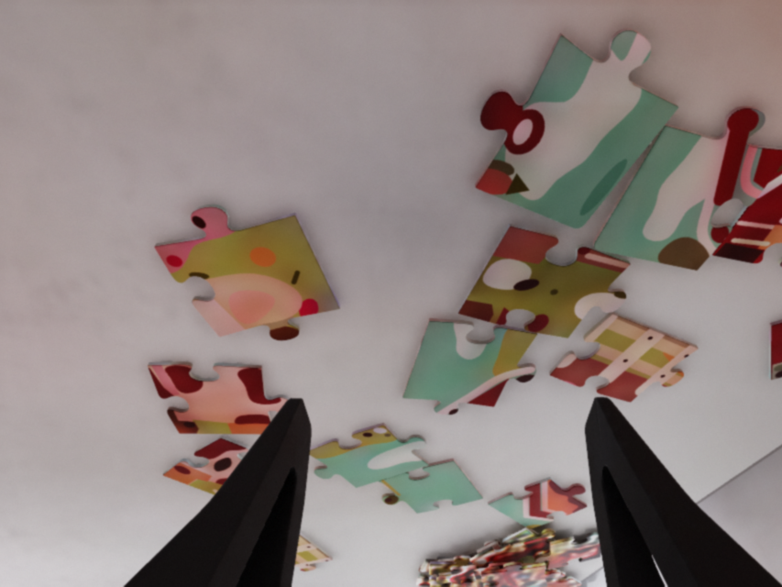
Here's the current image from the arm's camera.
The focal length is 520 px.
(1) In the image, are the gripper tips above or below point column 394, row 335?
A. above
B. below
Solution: B
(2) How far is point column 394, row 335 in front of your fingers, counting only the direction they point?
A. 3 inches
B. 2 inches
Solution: A
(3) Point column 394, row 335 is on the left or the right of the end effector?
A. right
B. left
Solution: B
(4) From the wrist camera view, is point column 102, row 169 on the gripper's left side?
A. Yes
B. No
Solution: A
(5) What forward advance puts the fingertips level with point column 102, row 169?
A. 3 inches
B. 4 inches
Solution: A
